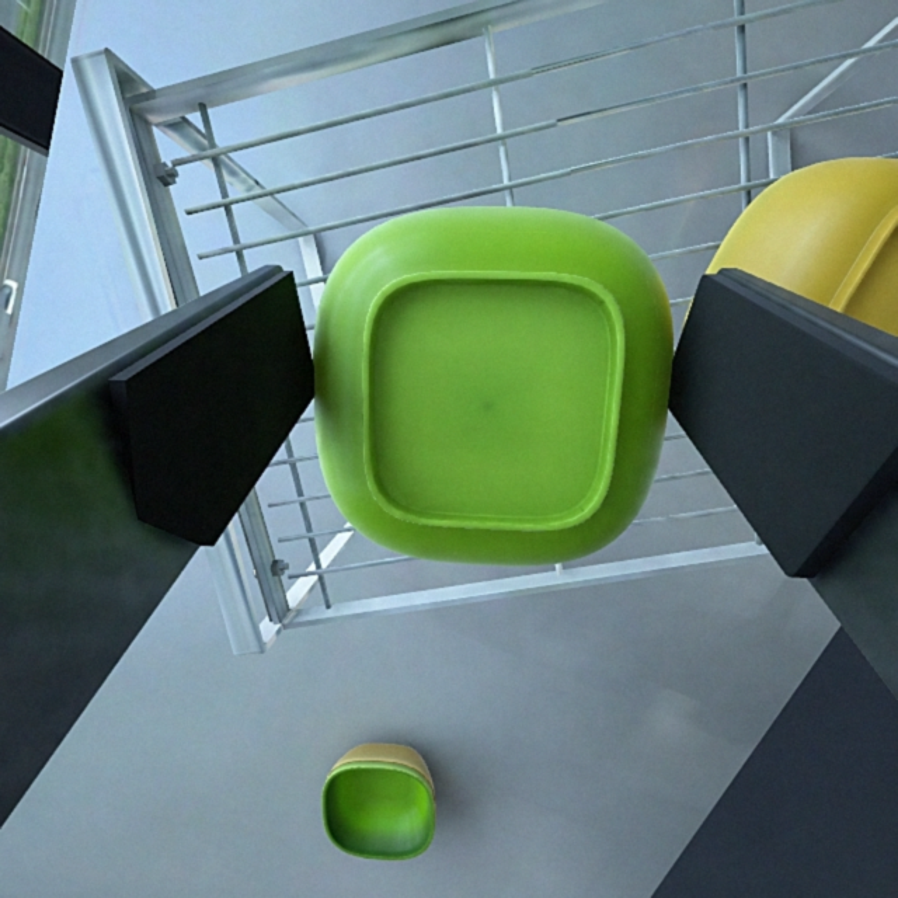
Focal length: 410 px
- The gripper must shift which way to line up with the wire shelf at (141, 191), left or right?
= left
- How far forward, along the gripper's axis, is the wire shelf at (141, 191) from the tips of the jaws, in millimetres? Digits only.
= 58
